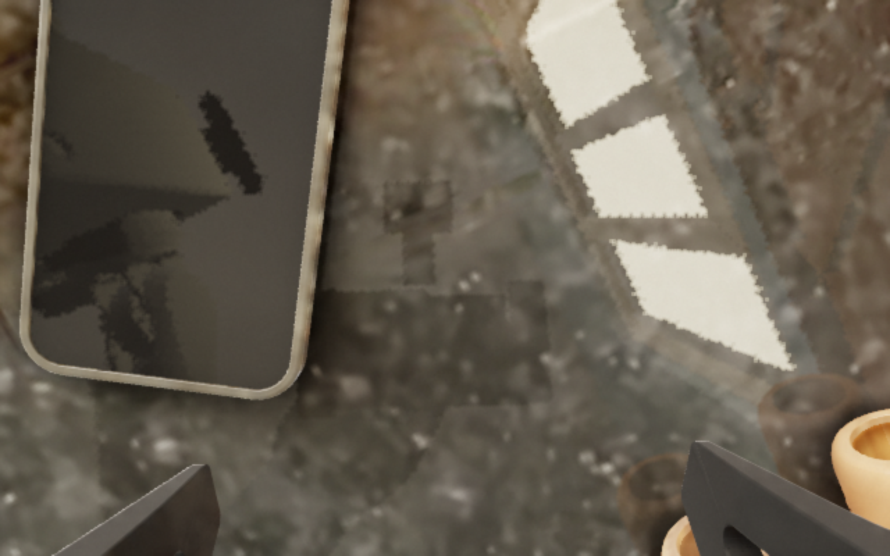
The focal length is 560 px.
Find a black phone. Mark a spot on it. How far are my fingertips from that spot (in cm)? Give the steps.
Where the fingertips would meet: pixel (451, 479), depth ≈ 10.6 cm
Black phone: pixel (227, 224), depth ≈ 15.1 cm
Forward = object depth − fingertip depth = 15.1 − 10.6 = 4.5 cm
Right of the fingertips ≈ -6.0 cm
Down from the fingertips ≈ -5.3 cm
Distance = √(forward² + right² + down²) = √(4.5² + (-6.0)² + (-5.3)²) = 9.2 cm
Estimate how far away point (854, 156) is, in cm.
16.9
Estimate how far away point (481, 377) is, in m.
0.171
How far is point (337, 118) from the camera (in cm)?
16.0
